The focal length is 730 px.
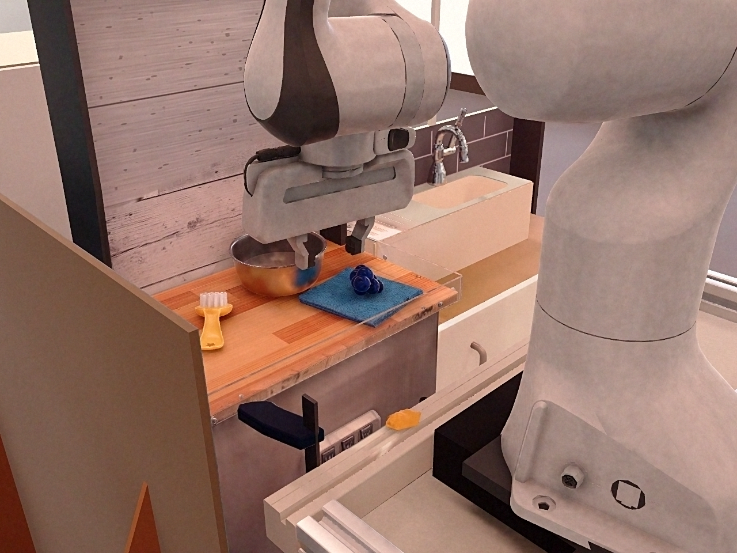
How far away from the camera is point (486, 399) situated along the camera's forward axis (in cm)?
66.7

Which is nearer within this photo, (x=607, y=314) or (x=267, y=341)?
(x=607, y=314)

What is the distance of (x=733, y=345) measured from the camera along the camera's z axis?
2.778ft

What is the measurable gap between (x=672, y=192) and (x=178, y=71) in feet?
1.803

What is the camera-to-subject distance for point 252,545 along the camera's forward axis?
78.1cm

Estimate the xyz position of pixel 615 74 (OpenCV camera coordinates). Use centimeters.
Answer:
(12.5, -10.3, 37.0)

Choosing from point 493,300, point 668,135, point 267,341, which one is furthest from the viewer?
point 493,300

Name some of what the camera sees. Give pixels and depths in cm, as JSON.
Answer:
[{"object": "blue toy grapes", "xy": [363, 283], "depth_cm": 81.6}, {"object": "yellow scrubber", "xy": [209, 302], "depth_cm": 78.8}]

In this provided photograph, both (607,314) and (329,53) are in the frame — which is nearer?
(607,314)

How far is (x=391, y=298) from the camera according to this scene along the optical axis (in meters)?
0.834

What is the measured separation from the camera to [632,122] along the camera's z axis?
483 mm

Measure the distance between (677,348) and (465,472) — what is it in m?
0.189

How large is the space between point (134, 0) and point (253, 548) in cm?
58.3

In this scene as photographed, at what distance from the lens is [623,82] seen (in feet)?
1.233

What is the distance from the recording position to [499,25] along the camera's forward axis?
372 millimetres

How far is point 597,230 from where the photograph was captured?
453mm

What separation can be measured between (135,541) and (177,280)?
0.362 meters

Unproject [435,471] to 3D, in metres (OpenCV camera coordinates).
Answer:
(0.060, 0.173, 0.647)
